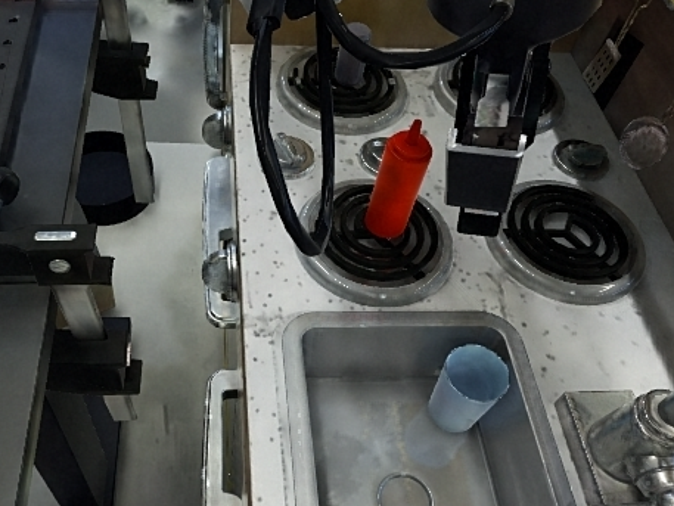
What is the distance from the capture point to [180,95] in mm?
1522

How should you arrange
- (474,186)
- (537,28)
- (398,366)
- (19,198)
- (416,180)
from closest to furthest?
1. (537,28)
2. (474,186)
3. (19,198)
4. (416,180)
5. (398,366)

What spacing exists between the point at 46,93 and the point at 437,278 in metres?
0.318

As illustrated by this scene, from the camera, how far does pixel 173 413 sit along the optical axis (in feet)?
3.335

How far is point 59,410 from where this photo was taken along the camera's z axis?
630mm

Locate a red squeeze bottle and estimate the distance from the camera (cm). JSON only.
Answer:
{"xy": [391, 204], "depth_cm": 51.1}

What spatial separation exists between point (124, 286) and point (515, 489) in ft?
2.813

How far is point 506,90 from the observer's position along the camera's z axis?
299mm

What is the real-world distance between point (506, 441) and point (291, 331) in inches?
7.14

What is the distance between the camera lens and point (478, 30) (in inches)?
8.77

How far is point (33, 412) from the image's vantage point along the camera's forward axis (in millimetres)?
274

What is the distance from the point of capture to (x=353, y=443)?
0.512 m

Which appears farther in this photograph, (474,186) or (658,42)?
(658,42)

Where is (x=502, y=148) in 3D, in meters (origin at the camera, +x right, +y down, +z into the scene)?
(0.068, -0.043, 0.289)

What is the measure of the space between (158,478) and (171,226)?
0.511 meters

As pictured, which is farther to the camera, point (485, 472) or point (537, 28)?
point (485, 472)

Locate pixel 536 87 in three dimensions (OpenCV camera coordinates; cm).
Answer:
(9.0, -7.5, 32.0)

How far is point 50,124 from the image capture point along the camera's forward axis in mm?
387

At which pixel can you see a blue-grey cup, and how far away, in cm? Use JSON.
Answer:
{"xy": [466, 382], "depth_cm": 54.4}
